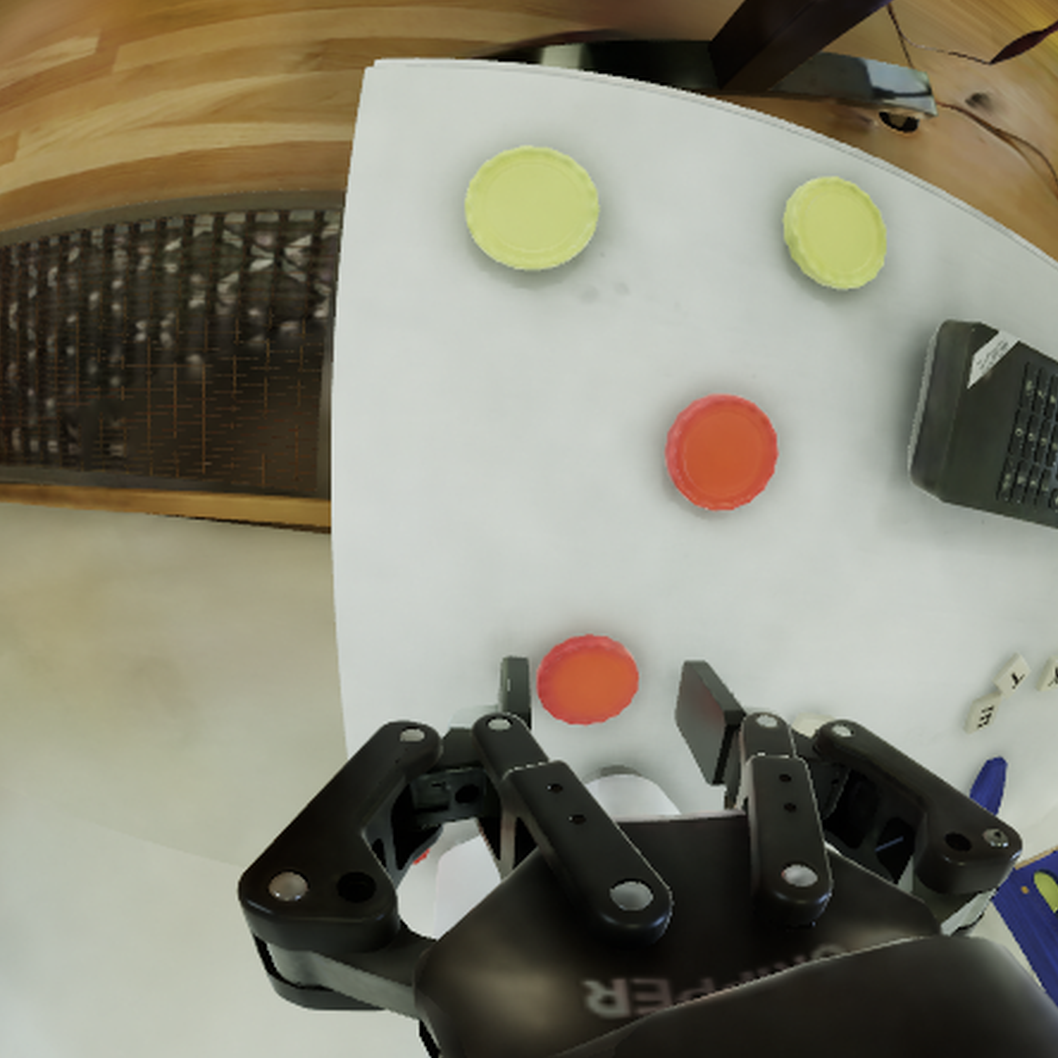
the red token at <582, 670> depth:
0.173 metres.
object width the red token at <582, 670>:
0.032 metres.
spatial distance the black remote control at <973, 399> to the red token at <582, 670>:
0.143 metres.
